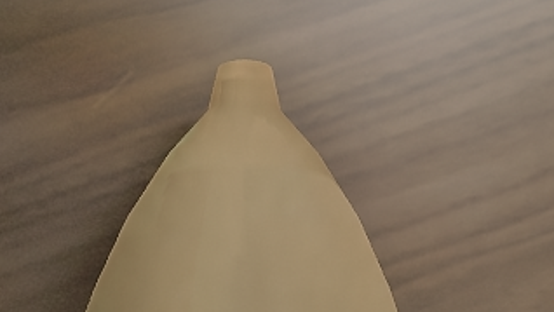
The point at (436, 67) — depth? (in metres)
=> 0.196
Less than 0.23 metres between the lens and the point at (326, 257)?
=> yes
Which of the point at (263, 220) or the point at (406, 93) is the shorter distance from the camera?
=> point at (263, 220)
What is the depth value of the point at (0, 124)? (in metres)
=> 0.197
